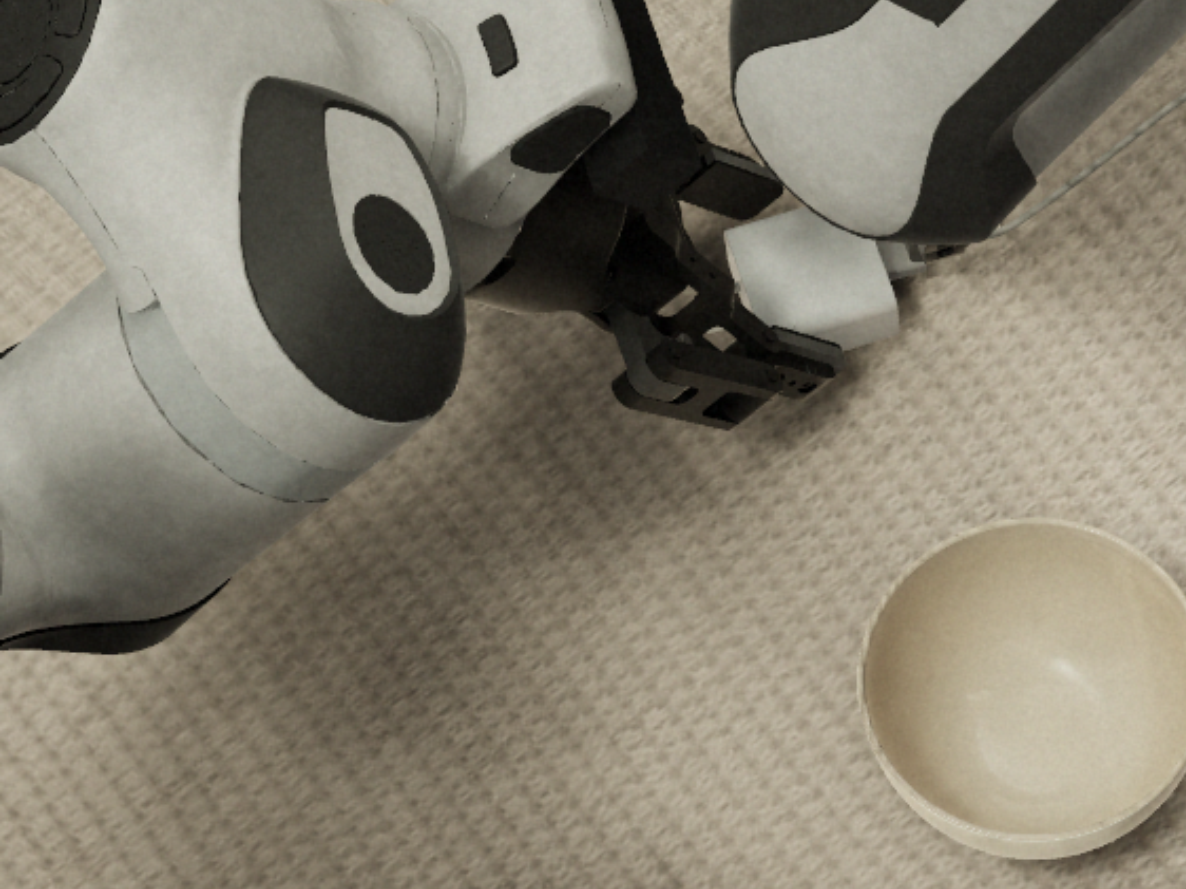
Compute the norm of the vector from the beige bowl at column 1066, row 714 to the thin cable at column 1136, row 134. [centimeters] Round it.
21 centimetres
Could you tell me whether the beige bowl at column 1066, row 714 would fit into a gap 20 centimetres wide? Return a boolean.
True
